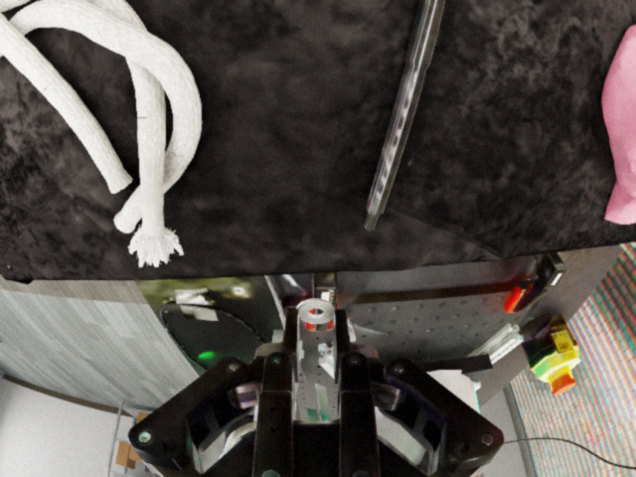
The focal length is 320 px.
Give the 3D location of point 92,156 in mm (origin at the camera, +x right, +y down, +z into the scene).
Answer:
(-117, -43, 132)

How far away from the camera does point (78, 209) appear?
0.167 meters

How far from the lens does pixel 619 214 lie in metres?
0.165

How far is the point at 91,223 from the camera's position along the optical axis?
0.575 feet

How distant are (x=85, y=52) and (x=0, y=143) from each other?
0.101m

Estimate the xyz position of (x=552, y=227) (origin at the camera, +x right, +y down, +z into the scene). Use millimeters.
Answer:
(175, -9, 193)

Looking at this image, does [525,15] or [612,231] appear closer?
[525,15]

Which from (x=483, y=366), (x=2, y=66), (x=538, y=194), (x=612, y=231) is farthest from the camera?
(x=483, y=366)

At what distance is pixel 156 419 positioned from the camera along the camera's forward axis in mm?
90

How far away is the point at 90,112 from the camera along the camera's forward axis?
0.403 feet

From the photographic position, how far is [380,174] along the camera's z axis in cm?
15.4

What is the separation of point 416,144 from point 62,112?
18.0 centimetres

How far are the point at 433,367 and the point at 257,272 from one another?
260mm

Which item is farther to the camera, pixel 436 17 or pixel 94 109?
pixel 94 109

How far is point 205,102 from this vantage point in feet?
0.436

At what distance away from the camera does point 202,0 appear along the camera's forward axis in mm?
100

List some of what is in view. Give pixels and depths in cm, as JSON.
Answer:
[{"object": "washer", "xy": [303, 306], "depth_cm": 16.5}, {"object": "emergency stop button", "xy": [550, 362], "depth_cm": 32.8}, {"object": "white rope", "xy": [170, 74], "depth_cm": 10.3}, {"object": "pen", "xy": [422, 23], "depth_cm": 10.3}]

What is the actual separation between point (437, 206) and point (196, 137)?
0.445 feet
